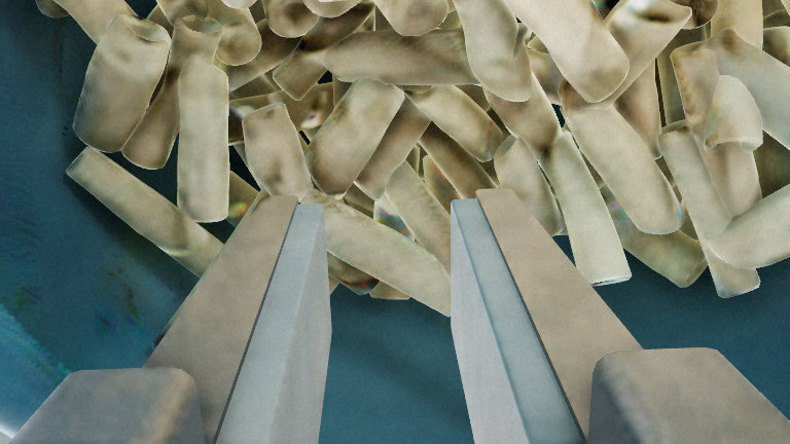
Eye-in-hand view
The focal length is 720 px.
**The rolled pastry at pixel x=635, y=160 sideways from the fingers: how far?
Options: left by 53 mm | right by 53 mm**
right by 53 mm

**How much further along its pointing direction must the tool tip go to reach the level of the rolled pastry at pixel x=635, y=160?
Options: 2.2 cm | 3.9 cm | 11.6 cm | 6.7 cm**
6.7 cm

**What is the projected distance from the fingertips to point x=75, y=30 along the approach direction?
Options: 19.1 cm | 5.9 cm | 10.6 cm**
10.6 cm

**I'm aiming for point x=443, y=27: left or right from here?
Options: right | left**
right

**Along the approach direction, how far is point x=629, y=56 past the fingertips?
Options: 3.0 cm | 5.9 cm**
5.9 cm

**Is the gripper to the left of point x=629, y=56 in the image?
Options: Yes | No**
Yes

